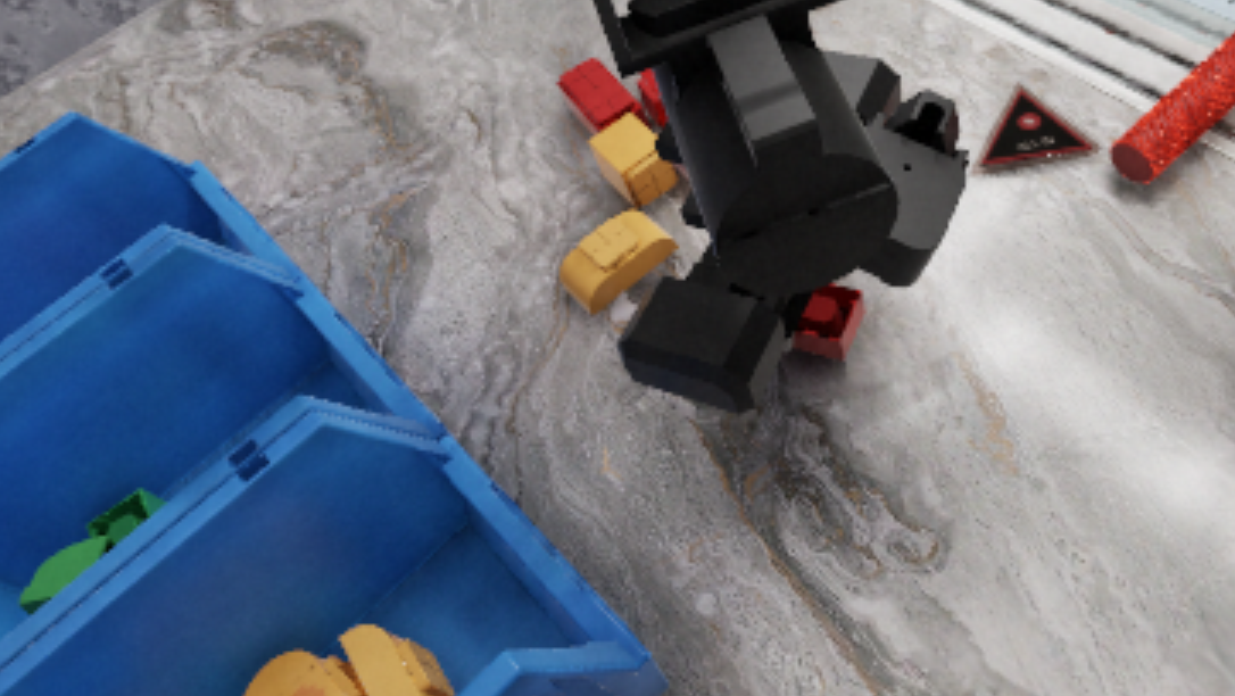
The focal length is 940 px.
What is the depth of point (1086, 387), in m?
0.445
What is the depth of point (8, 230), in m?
0.535
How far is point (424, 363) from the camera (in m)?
0.538
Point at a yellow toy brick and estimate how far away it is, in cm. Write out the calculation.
Pixel: (608, 254)
Edges: (570, 292), (654, 224)
Size in the image = √((654 - 570)² + (292 - 224)²) = 108 px
Real size ≈ 6.1 cm
Distance = focal length × real size / size in the image = 940 × 6.1 / 108 = 53.1 cm
